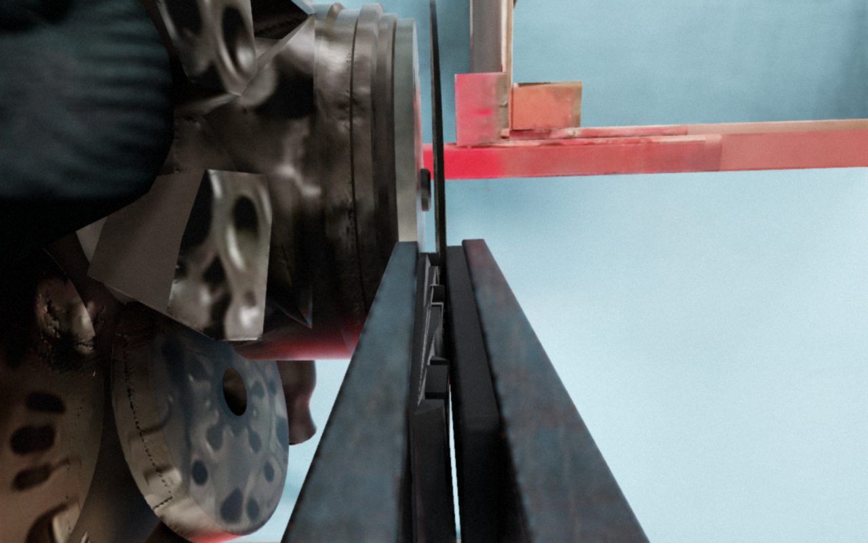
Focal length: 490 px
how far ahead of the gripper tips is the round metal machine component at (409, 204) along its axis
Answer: about 2 inches
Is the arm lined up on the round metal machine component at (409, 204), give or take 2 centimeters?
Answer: yep
